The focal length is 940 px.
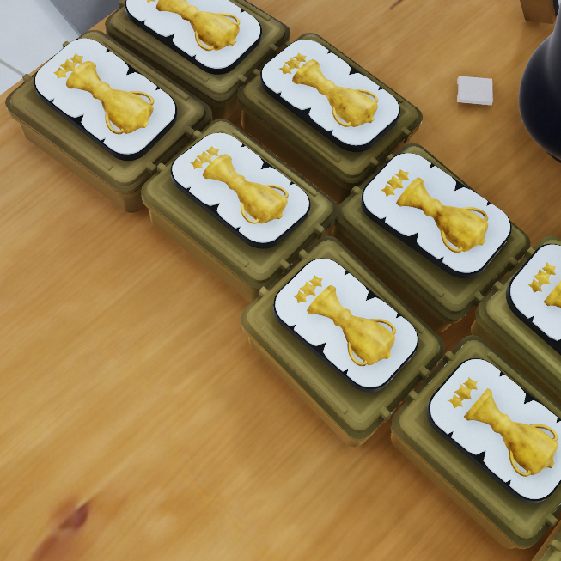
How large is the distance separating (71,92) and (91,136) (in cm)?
3.0

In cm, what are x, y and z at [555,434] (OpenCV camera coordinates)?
(13.9, 7.8, 47.1)

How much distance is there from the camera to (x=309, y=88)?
0.548 meters

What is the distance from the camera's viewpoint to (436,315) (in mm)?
518

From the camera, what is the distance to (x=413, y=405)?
1.590ft

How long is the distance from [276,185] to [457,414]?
0.523 ft

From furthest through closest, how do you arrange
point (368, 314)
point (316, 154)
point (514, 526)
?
point (316, 154) → point (368, 314) → point (514, 526)

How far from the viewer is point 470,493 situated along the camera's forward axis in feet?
1.543

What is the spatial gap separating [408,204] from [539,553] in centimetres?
19.8

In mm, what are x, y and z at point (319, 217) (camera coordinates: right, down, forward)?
(22, -35, 523)

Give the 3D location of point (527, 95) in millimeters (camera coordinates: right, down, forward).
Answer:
(150, -112, 560)

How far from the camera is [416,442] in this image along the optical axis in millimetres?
478

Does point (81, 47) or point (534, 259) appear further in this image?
point (81, 47)

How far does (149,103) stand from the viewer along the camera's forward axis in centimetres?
53.9

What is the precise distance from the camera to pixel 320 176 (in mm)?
560

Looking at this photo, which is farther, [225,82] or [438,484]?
[225,82]

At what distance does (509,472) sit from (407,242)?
0.443ft

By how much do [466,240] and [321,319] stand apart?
9.1 centimetres

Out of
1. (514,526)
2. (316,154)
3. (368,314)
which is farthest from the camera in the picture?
(316,154)

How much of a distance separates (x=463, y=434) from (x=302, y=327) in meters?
0.098

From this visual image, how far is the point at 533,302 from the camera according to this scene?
501 mm

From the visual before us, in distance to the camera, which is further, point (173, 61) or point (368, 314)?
point (173, 61)

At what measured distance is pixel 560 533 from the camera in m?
0.466
